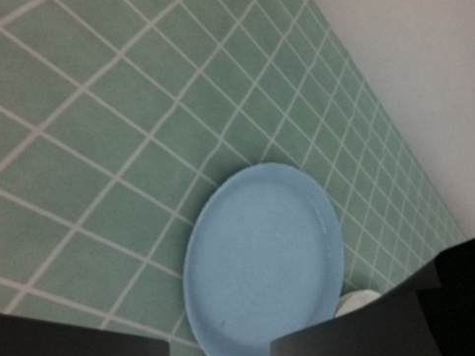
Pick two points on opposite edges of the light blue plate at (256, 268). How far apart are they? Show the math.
Real size ≈ 18.3 cm
Edges: (192, 331), (329, 201)
Apparent size = √((329 − 192)² + (331 − 201)²) = 189 px
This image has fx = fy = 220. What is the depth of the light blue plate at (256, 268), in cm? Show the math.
Distance from the camera = focal length × real size / apparent size = 220 × 18.3 / 189 = 21.3 cm
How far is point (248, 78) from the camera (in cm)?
22.1
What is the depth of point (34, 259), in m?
0.125
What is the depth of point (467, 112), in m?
0.324
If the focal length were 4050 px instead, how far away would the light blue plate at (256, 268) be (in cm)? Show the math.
Distance from the camera = focal length × real size / apparent size = 4050 × 18.3 / 189 = 392.1 cm
